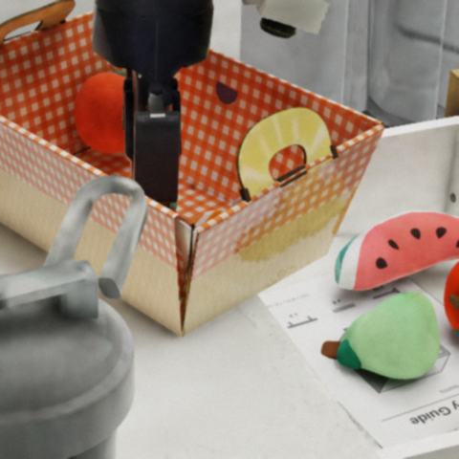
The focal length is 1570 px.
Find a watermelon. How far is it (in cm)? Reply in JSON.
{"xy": [365, 256], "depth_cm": 126.5}
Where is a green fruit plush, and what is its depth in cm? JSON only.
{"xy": [374, 344], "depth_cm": 117.5}
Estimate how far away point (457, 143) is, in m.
1.366
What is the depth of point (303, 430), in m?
0.898
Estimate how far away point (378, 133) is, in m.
1.001
